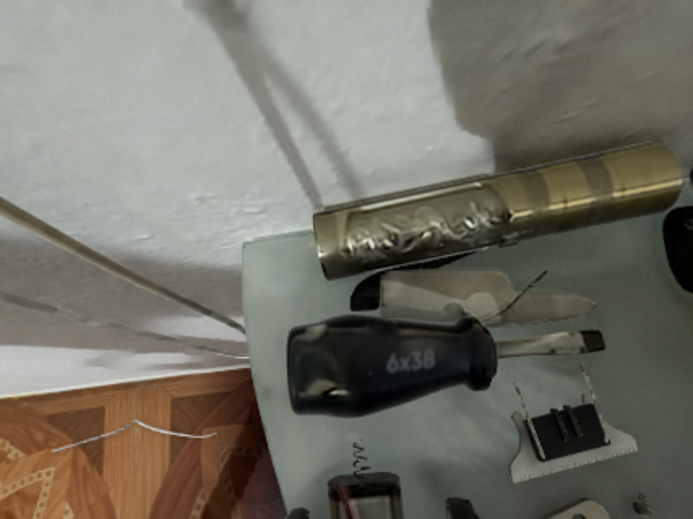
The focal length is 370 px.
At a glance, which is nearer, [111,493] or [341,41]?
[341,41]

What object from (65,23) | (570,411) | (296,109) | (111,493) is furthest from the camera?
(111,493)

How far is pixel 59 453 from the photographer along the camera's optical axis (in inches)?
31.55

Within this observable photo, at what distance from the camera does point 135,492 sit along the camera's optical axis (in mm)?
766

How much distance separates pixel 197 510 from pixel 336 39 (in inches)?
36.33

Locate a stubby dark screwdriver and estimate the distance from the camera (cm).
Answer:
[364, 357], 9.3 cm

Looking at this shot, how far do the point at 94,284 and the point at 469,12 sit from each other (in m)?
0.177

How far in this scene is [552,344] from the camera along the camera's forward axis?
0.109 metres

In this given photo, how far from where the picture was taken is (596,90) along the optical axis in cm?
9.0

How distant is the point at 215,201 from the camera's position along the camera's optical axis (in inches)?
4.36

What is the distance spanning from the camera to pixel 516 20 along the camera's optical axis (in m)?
0.068

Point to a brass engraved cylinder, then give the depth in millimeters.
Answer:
[521,193], 108 millimeters

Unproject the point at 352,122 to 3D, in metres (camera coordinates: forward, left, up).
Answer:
(0.088, -0.002, 0.032)

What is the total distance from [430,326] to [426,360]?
1.1cm

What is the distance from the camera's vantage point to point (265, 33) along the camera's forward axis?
0.062 m

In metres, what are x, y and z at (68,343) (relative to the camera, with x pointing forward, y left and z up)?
(0.294, 0.220, -0.066)

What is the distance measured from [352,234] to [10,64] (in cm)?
7.9

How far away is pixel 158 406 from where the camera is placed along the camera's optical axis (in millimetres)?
815

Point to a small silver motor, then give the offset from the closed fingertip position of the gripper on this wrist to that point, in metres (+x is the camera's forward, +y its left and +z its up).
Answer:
(352, 497), offset (0.011, 0.006, -0.001)

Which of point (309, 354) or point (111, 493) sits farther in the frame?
point (111, 493)
